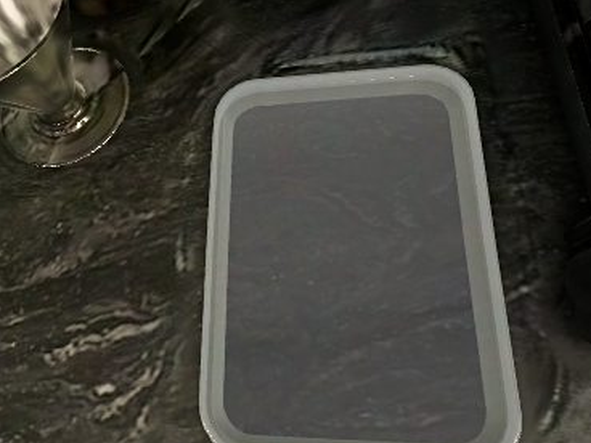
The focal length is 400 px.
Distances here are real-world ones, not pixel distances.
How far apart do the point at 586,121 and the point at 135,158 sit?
25.1 cm

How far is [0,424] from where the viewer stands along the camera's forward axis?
204 mm

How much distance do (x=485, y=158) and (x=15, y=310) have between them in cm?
29.5

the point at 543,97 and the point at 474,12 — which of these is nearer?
the point at 543,97

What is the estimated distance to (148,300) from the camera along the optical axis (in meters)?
0.226

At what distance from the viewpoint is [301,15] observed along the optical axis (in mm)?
292

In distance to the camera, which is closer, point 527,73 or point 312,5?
point 527,73

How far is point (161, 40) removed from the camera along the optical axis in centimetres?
29.2

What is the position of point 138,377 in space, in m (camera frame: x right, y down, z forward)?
(-0.088, 0.088, 0.210)

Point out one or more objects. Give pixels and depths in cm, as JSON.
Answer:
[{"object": "plastic tub lid", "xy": [368, 299], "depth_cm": 21.9}]

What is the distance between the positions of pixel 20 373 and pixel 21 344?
0.017 m

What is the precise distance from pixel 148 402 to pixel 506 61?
0.957 ft

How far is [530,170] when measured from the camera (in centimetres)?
24.3

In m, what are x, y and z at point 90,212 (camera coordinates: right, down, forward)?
(-0.132, -0.005, 0.247)

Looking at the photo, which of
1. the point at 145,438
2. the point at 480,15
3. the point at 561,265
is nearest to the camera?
the point at 145,438

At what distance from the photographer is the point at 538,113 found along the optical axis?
25.5 cm

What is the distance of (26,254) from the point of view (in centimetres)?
23.9

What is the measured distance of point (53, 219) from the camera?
24.7 centimetres
